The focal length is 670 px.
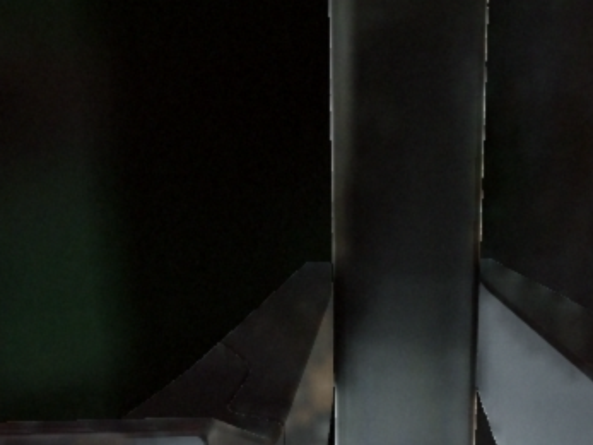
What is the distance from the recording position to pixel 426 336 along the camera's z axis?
9.9 centimetres

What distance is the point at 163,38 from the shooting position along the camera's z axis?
20.6cm

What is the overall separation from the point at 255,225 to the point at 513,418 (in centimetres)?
15.4

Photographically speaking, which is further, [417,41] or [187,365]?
[187,365]

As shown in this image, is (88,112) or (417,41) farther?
(88,112)

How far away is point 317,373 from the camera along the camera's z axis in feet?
0.267

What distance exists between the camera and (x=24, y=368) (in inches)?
8.23

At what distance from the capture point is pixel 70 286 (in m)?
0.210

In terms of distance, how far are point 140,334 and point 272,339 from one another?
15.5cm

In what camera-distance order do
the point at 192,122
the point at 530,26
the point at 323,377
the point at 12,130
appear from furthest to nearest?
the point at 192,122, the point at 12,130, the point at 530,26, the point at 323,377

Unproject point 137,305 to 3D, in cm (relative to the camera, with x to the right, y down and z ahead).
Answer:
(-5.1, 2.6, 22.0)

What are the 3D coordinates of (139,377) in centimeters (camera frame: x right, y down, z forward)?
(-5.1, 5.0, 22.6)

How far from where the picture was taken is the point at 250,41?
0.218 meters

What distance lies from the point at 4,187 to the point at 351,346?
134mm

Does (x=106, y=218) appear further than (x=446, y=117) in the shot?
Yes

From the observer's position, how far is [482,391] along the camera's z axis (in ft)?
0.324

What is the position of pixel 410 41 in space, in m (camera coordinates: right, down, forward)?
(0.016, -0.024, 0.089)

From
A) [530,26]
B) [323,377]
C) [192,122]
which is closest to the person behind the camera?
[323,377]

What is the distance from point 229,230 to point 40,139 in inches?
2.60

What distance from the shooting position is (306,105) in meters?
0.232

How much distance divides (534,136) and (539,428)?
7.6 cm

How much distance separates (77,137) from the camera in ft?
0.660

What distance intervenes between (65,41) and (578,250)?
14.9 centimetres
